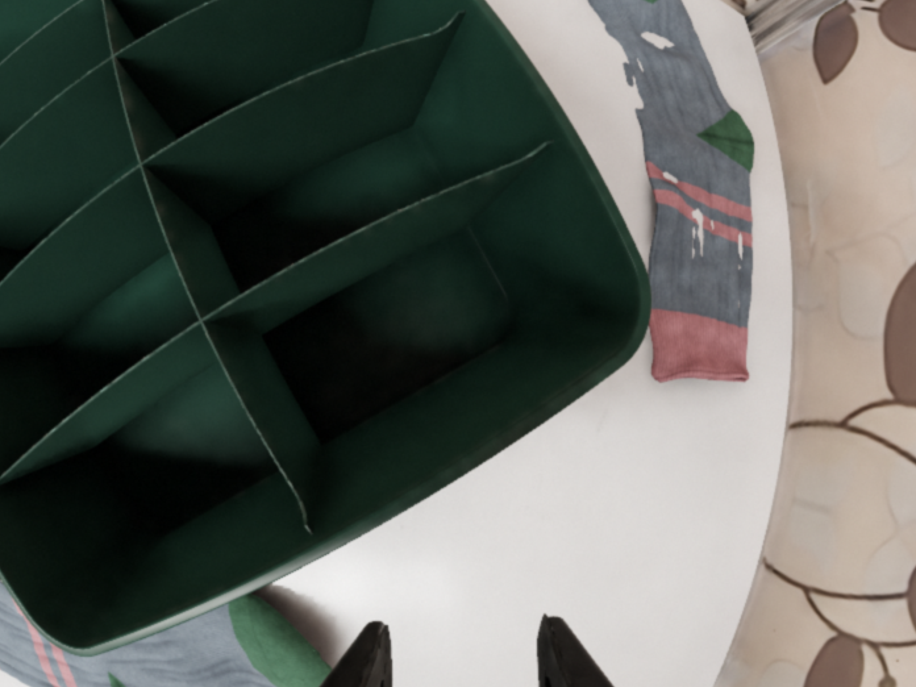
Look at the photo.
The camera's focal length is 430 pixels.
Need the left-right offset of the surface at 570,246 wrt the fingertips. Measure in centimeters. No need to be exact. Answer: Right by 3 centimetres
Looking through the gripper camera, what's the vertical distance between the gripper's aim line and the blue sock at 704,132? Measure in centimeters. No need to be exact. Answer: Up by 17 centimetres
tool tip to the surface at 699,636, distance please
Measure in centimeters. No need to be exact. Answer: Roughly 26 centimetres
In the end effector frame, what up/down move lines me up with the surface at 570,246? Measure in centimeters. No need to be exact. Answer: Up by 8 centimetres
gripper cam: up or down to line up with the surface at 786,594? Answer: Down
